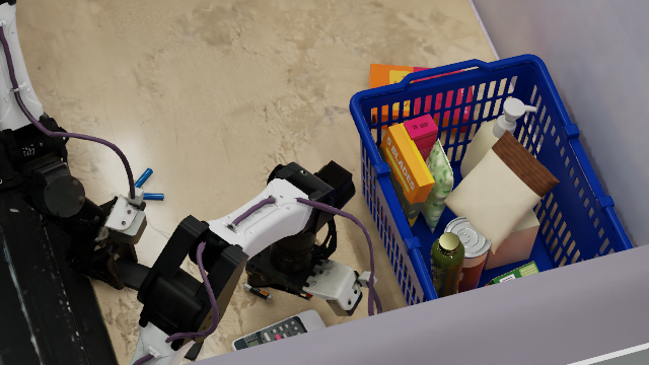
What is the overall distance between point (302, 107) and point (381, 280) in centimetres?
31.5

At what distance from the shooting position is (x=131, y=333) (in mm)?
2872

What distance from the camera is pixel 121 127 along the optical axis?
3059 millimetres

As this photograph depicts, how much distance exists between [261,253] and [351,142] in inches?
13.64

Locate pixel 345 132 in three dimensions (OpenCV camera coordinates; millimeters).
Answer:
(31, -75, 3088)

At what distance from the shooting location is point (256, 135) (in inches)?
120.93

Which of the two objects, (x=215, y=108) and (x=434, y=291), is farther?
(x=215, y=108)

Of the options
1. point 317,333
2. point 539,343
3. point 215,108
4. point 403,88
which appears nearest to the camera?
point 317,333

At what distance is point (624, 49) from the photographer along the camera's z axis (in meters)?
2.747

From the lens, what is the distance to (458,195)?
290.2 cm

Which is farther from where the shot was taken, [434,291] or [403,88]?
[403,88]

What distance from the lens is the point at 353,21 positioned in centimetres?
320.3

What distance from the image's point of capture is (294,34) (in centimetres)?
318.0

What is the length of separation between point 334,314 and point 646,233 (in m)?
0.450

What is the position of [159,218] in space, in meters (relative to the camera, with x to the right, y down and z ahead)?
(-0.236, 0.052, 2.978)

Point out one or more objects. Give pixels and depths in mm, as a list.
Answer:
- blue shopping basket [568,205]: 2900 mm

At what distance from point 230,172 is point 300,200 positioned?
0.451 meters

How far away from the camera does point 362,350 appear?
6.166 ft
